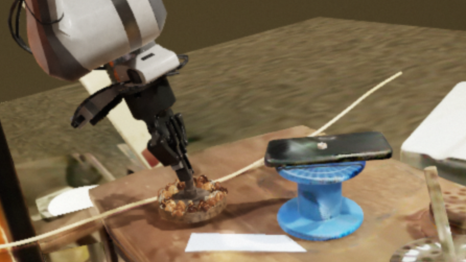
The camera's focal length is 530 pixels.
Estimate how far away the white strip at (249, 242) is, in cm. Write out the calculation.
Actual size ≈ 16.8 cm
Endpoints: (188, 242), (295, 242)
Size in the image = 295 − 188 = 107 px
Distance from the camera = focal length × actual size ÷ size in the image = 530 × 16.8 ÷ 107 = 83.2 cm
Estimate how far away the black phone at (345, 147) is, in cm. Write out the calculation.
Actual size ≈ 18.5 cm
Endpoints: (265, 153), (389, 144)
Size in the image = √((389 − 265)² + (153 − 144)²) = 124 px
Distance from the camera = focal length × actual size ÷ size in the image = 530 × 18.5 ÷ 124 = 79.1 cm
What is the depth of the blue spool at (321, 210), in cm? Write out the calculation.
Actual size ≈ 11.7 cm
Endpoints: (320, 163), (323, 241)
Size in the image = √((323 − 320)² + (241 − 163)²) = 78 px
Distance from the camera = focal length × actual size ÷ size in the image = 530 × 11.7 ÷ 78 = 79.5 cm
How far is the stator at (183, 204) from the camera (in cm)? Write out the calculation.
Actual size ≈ 11.9 cm
Endpoints: (163, 218), (219, 181)
Size in the image = √((219 − 163)² + (218 − 181)²) = 67 px
Distance from the camera = focal length × actual size ÷ size in the image = 530 × 11.9 ÷ 67 = 94.1 cm
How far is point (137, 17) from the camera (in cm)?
68.0
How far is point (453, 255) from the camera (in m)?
0.66
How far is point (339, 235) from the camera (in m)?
0.81
